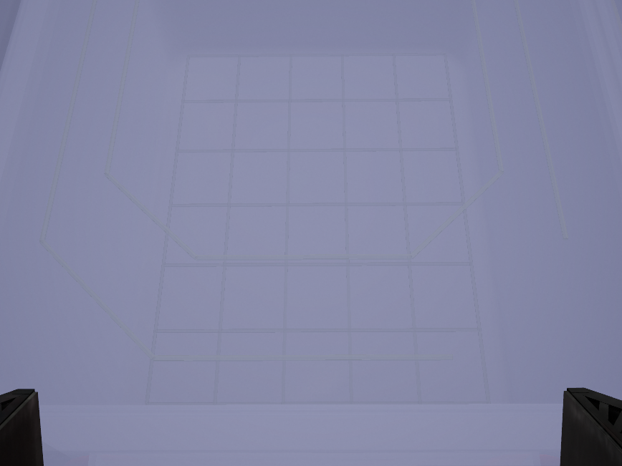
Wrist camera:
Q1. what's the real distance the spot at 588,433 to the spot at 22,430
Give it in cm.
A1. Looks like 7.4 centimetres.

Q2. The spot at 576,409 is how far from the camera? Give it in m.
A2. I'd estimate 0.099 metres.

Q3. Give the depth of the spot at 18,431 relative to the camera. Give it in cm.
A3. The depth is 9.7 centimetres.

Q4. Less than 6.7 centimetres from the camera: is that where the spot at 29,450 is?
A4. No.

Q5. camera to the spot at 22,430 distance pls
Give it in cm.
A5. It's 9.9 centimetres away.

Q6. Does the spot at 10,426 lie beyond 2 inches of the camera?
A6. Yes.

